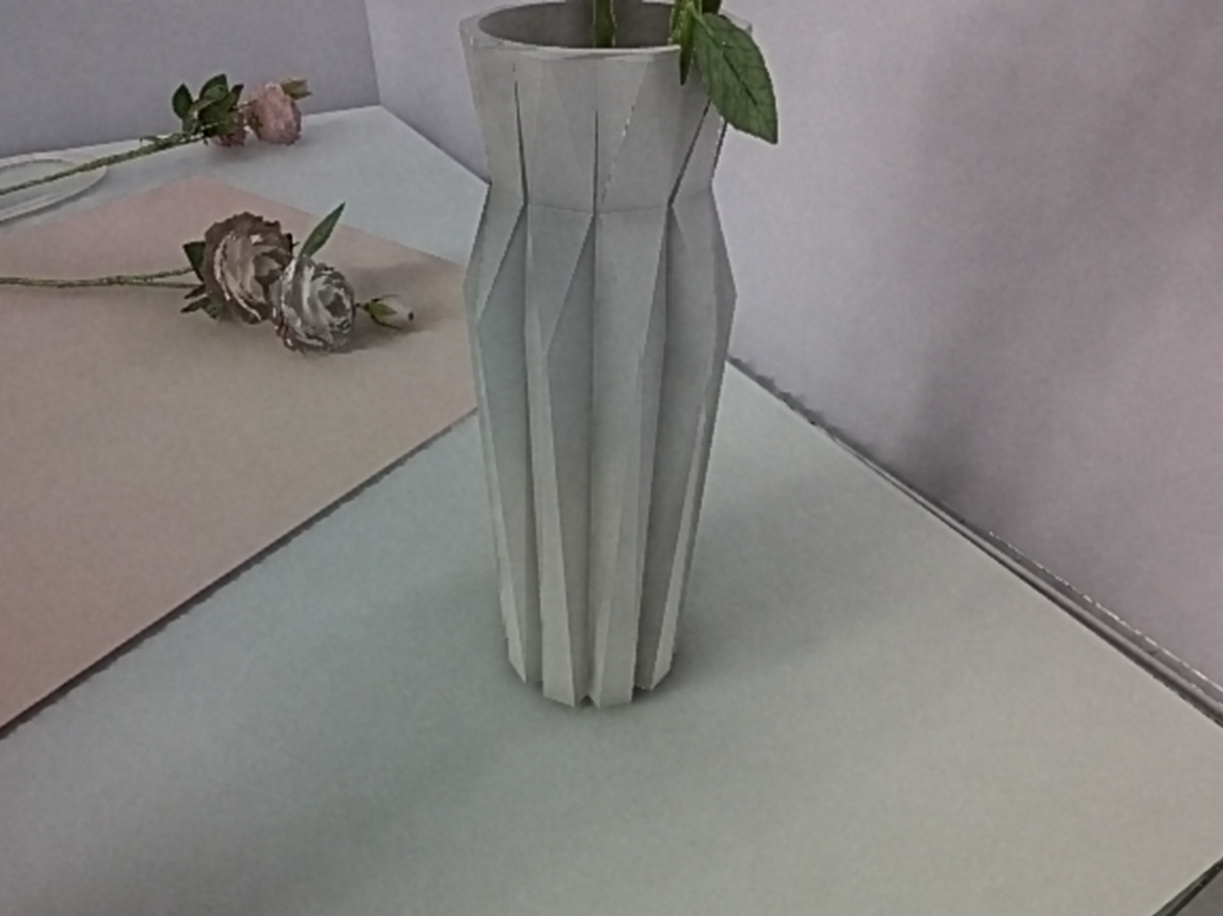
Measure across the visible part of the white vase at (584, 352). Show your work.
True span ≈ 8.4 cm
Edge pixels: (470, 360), (728, 344)
Span in pixels = √((728 - 470)² + (360 - 344)²) = 258 px
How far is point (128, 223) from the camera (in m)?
0.714
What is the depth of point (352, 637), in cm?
35.4
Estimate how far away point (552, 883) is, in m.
0.271
